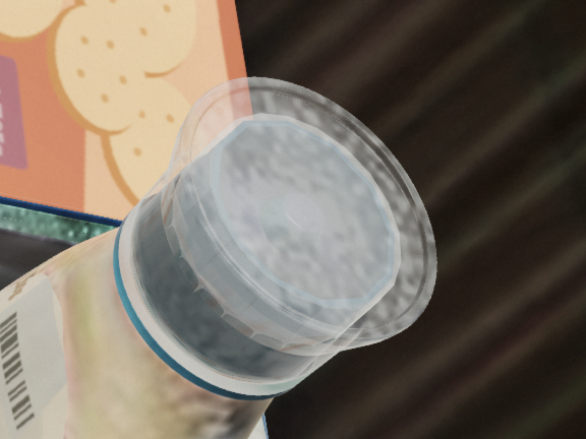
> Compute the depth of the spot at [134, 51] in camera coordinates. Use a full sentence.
Along the camera's viewing axis, the spot at [134, 51] is 70.5 cm out.
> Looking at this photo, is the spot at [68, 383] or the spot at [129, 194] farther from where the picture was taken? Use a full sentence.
Comparing the spot at [68, 383] with the spot at [129, 194], the object at greater depth is the spot at [129, 194].
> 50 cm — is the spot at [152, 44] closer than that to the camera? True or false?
false
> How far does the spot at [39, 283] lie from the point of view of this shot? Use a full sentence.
The picture puts the spot at [39, 283] at a depth of 59.8 cm.
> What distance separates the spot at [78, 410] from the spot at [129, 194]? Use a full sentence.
The actual distance between the spot at [78, 410] and the spot at [129, 194] is close to 10.9 cm.
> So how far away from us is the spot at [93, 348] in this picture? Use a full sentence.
Seen from the camera, the spot at [93, 348] lies at a depth of 57.4 cm.
